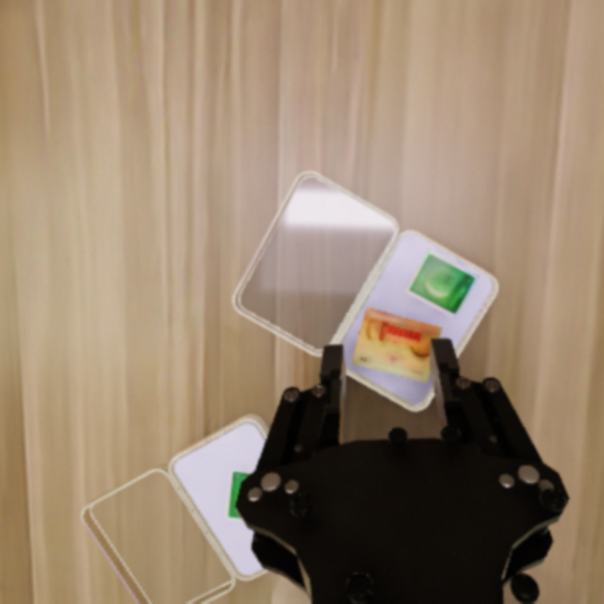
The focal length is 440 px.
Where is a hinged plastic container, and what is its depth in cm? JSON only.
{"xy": [316, 227], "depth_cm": 22.4}
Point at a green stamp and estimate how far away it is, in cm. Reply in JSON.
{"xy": [449, 285], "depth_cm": 21.8}
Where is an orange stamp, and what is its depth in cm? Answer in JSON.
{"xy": [383, 353], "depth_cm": 22.2}
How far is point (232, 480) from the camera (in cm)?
23.5
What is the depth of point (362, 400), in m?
0.236
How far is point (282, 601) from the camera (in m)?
0.251
